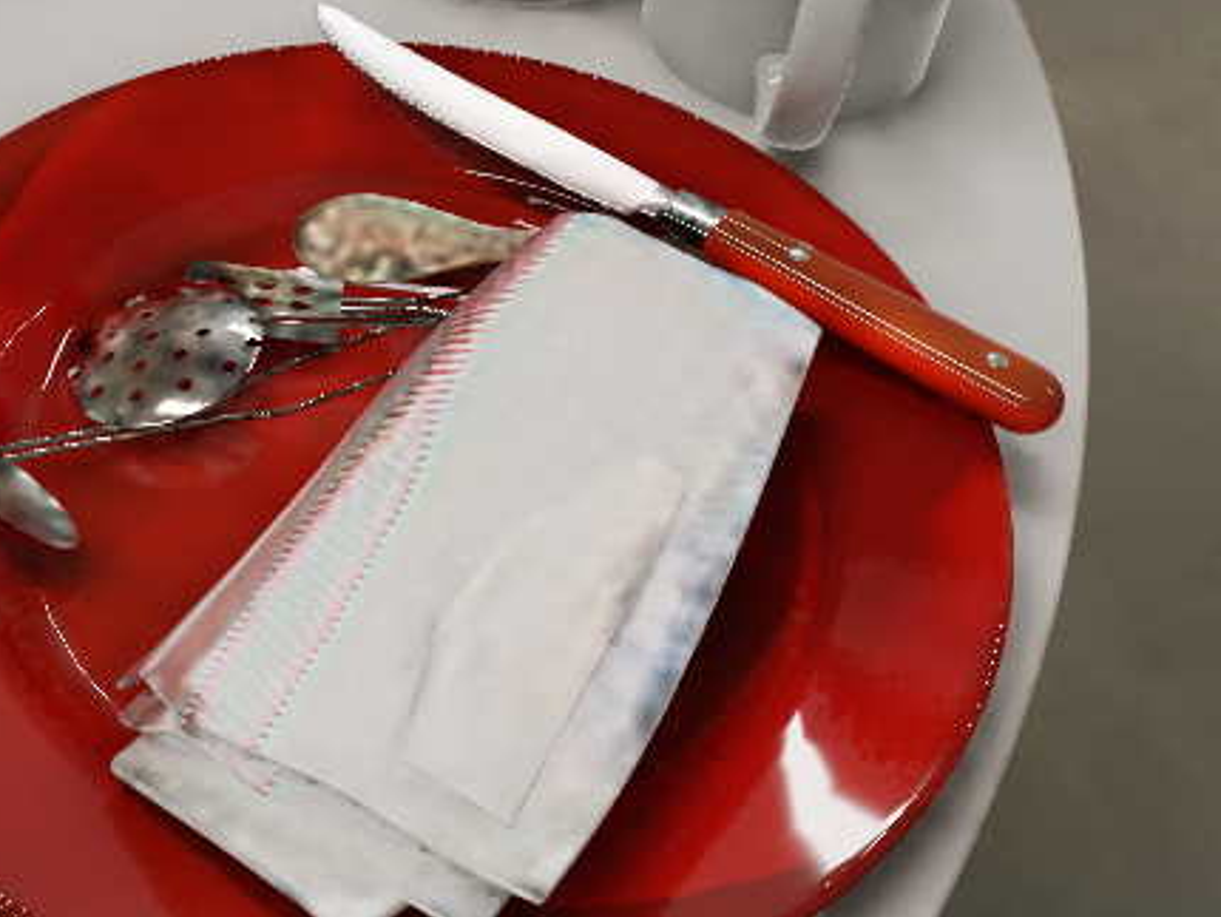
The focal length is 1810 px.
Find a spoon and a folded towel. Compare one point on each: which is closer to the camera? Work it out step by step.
Spoon: pixel (410, 248), depth ≈ 43.4 cm
Folded towel: pixel (450, 540), depth ≈ 34.6 cm
Comparison: 34.6 < 43.4
Closer to the camera: folded towel
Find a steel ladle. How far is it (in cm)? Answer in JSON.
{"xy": [12, 509], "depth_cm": 37.9}
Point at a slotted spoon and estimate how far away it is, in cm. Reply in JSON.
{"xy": [129, 333], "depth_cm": 40.4}
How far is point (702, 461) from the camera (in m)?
0.355
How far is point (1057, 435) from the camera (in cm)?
42.7
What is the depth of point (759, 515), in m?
0.401
